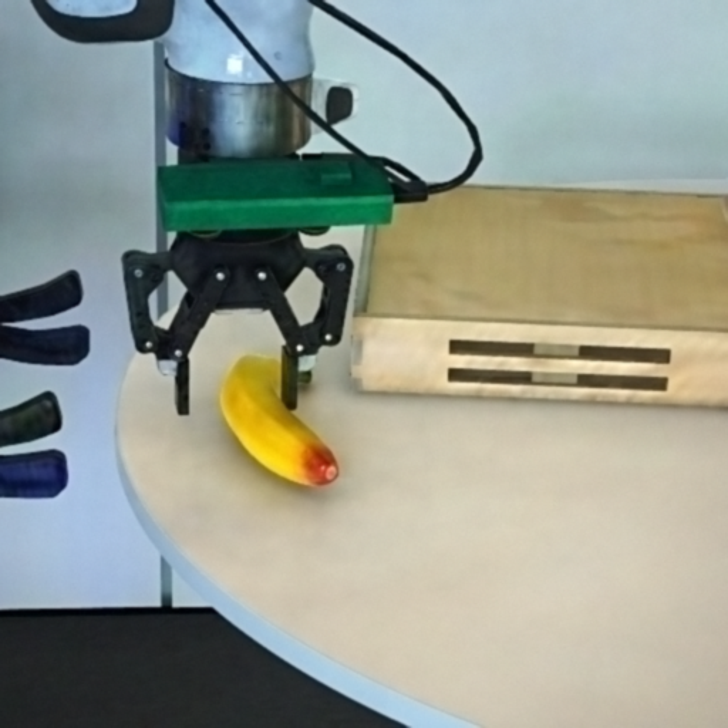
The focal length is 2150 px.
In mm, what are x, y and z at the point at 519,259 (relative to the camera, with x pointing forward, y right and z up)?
(1533, 111, 75)

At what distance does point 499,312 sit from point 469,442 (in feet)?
0.361

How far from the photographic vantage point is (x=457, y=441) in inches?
53.98

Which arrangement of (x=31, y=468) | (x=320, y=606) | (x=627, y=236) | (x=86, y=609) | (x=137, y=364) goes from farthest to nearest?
(x=86, y=609) > (x=627, y=236) > (x=137, y=364) > (x=31, y=468) > (x=320, y=606)

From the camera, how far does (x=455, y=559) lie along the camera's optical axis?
1.222m

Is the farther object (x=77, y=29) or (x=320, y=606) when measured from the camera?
(x=77, y=29)

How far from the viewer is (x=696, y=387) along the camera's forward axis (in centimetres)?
142.8

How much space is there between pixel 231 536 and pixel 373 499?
0.098 meters

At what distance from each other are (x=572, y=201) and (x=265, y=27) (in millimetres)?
491

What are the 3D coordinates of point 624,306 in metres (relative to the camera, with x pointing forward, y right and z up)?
(1.452, 0.176, 0.039)

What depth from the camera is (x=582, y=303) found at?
1.454 metres

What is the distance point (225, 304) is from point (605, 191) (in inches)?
18.34

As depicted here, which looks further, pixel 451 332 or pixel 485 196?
pixel 485 196

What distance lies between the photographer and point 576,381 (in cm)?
143.8

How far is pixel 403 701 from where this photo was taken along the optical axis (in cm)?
108.5

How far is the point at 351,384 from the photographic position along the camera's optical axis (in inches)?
56.65

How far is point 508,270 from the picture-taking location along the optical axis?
1510 mm

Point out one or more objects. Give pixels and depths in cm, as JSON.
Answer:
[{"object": "yellow banana", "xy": [300, 454], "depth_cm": 128.3}, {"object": "wooden crate", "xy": [445, 273], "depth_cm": 150.2}]
